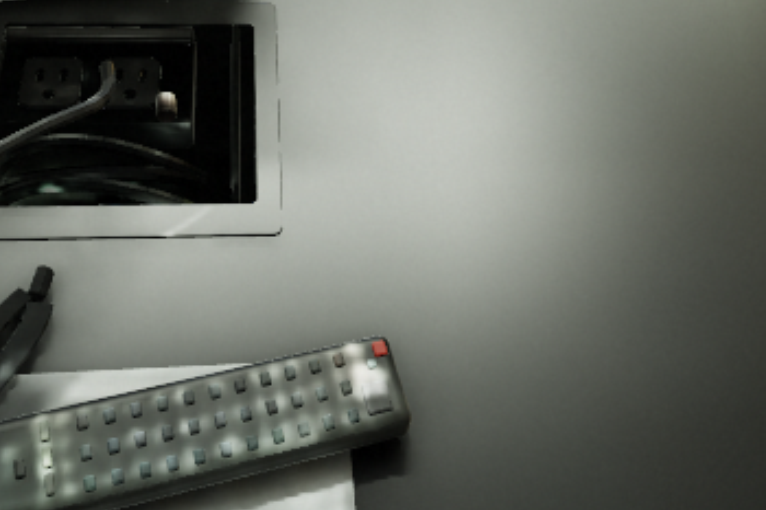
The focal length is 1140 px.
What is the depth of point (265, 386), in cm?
48.5
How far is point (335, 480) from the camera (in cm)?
48.2
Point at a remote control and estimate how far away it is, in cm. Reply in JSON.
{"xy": [362, 399], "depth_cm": 48.8}
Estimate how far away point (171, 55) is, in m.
0.626
